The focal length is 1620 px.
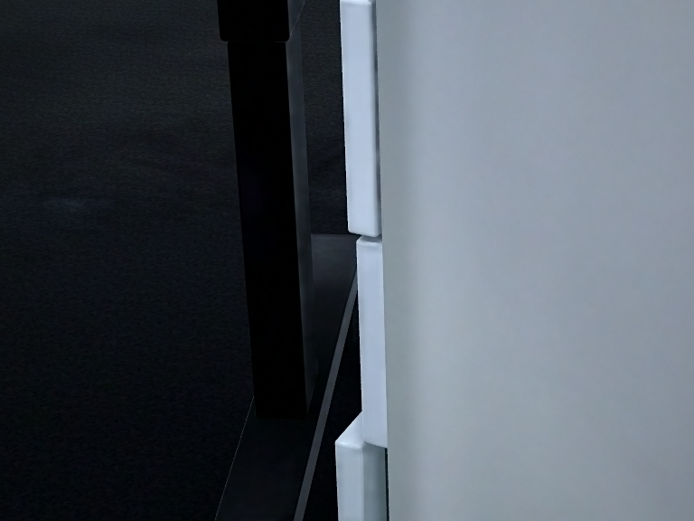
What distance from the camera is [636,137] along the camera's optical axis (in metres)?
0.819

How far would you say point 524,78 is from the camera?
83.4 centimetres

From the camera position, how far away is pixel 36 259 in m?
1.801

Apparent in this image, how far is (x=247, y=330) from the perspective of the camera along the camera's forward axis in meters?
1.644

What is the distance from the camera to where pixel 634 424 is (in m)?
0.895

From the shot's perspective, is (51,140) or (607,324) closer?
(607,324)

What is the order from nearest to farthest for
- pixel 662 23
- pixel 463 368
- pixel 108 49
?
1. pixel 662 23
2. pixel 463 368
3. pixel 108 49

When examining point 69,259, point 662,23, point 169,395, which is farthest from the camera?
point 69,259

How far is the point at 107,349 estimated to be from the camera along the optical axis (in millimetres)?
1620

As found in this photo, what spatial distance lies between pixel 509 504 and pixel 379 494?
106 mm

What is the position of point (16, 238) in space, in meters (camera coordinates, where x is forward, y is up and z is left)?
(1.849, 0.025, 0.377)

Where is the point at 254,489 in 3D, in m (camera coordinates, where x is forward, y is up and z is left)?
(1.212, -0.171, 0.069)

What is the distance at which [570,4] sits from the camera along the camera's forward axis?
0.804 meters

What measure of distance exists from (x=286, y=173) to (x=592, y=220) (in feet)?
1.240

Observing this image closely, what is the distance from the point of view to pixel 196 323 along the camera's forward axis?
166.1cm

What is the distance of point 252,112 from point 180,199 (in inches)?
30.45

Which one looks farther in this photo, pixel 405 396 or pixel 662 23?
pixel 405 396

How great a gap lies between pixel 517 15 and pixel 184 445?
2.440 ft

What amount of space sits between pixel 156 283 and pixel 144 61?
689mm

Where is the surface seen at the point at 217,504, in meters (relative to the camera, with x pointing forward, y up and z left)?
(1.383, -0.208, 0.111)

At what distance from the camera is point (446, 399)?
0.948m

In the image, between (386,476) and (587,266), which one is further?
(386,476)

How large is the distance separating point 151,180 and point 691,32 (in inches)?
49.69
